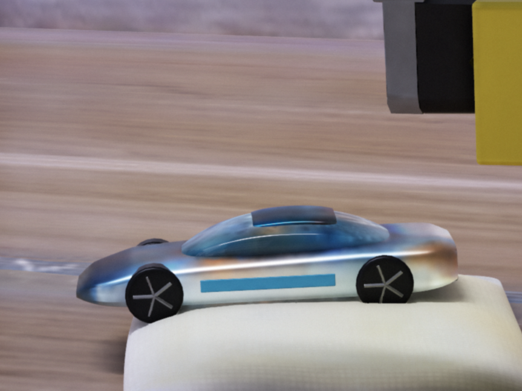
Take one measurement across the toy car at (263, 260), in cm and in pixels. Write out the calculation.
True size ≈ 7.6 cm
Opposite edges: (78, 276), (456, 245)
Size in the image = √((456 − 78)² + (276 − 245)²) = 379 px
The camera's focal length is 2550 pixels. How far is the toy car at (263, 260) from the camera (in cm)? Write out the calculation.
Depth = focal length × true size ÷ size in the image = 2550 × 7.6 ÷ 379 = 51.1 cm
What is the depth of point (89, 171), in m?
0.677
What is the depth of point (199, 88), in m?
0.773
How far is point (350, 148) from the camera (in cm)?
69.0
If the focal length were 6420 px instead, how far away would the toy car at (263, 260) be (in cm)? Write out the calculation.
Depth = focal length × true size ÷ size in the image = 6420 × 7.6 ÷ 379 = 128.7 cm
